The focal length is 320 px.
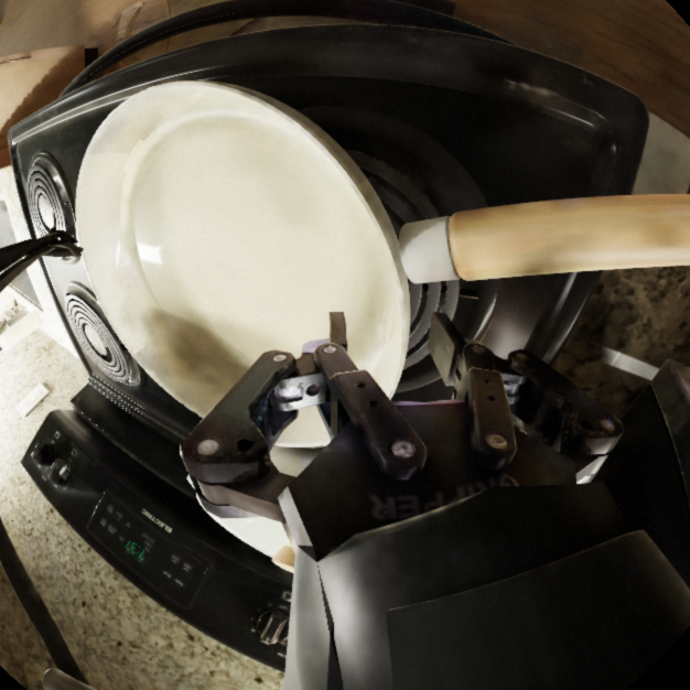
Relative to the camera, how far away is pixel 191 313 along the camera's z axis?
280 millimetres

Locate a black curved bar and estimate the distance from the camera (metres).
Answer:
[267,8], 0.154 metres

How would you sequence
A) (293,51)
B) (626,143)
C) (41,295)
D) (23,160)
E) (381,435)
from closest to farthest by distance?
(381,435) < (626,143) < (293,51) < (23,160) < (41,295)

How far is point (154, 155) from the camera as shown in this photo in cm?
18.6

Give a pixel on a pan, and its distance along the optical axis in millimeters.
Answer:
[211,249], 224 millimeters

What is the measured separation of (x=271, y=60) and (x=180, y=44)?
1.400 m

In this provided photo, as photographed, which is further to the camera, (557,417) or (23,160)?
(23,160)

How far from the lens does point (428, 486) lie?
71mm

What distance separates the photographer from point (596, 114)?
9.9cm

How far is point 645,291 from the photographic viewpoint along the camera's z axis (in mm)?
193

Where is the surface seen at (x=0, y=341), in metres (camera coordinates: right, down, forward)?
(-1.102, 0.011, 0.616)

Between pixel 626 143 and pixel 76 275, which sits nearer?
pixel 626 143

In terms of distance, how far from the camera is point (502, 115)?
12.6 cm

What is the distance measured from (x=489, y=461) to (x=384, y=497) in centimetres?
2.8

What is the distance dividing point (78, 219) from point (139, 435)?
1.540ft

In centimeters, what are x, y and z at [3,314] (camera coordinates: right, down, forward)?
(-134.8, -9.3, 76.7)

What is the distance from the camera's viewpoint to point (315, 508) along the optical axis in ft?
0.214

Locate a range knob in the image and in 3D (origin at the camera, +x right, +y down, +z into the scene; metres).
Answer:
(275, 632), at (-0.083, 0.380, 0.303)

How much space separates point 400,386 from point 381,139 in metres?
0.184

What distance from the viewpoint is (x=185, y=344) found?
12.27 inches
